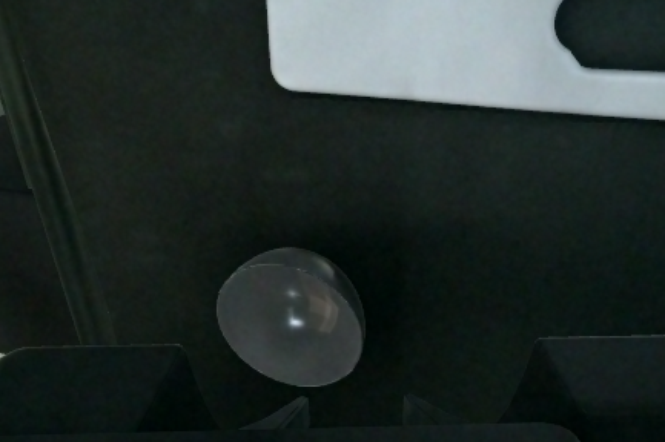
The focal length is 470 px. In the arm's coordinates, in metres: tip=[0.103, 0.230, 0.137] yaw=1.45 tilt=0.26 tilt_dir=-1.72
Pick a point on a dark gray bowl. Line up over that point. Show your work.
Dark gray bowl: at (287, 327)
Going straight down, the gripper lands at: (391, 287)
Offset right in the image ~ -0.046 m
Offset up in the image ~ -0.024 m
Image right, in the arm's axes = (cos(yaw), sin(yaw)) = (cos(1.45), sin(1.45)) = (0.121, 0.993)
Image up, in the arm's axes = (-sin(yaw), cos(yaw)) = (-0.993, 0.121)
Move = offset right * image right + offset up * image up = -0.046 * (0.121, 0.993) + (-0.024) * (-0.993, 0.121) = (0.018, -0.049) m
Target = tip + move = (0.103, 0.230) + (0.018, -0.049) = (0.121, 0.181) m
Length of the move = sqrt(0.018**2 + (-0.049)**2) = 0.052 m
Lined up before the move (within 0.02 m)? 0.052 >= 0.02, so no
